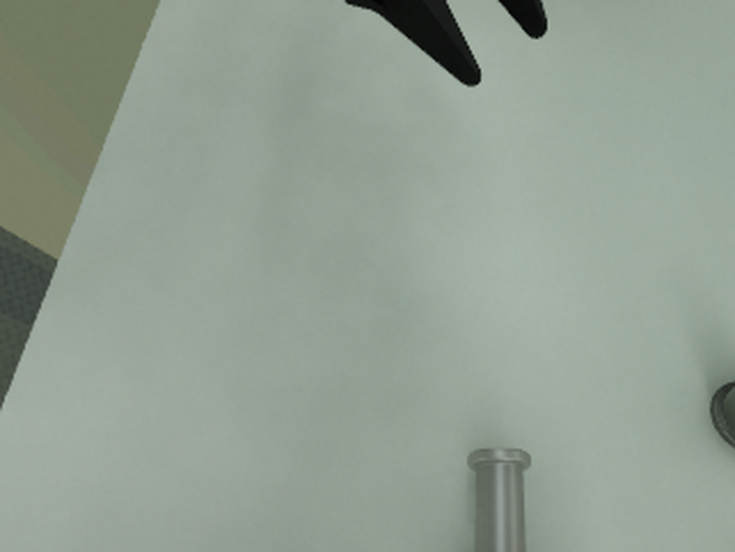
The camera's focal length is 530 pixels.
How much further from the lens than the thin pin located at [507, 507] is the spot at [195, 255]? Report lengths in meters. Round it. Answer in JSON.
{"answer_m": 0.13}
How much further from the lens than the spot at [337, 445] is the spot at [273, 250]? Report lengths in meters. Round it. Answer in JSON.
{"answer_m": 0.06}
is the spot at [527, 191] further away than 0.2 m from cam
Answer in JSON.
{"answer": true}
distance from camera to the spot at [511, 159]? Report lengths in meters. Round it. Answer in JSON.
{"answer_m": 0.27}
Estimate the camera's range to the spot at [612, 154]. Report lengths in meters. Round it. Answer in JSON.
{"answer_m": 0.26}
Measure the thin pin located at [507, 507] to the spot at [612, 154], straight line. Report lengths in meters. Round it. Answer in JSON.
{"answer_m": 0.20}
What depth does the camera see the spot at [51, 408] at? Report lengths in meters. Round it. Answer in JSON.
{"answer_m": 0.24}
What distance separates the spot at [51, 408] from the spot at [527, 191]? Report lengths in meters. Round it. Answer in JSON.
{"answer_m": 0.22}
